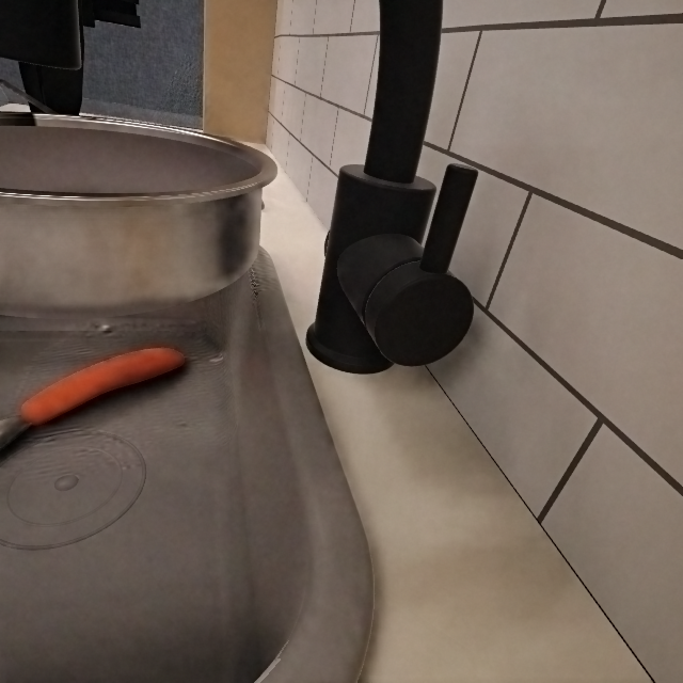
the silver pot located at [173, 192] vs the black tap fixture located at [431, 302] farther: The black tap fixture
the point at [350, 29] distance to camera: 10.2 inches
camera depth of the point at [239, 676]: 5.1 inches
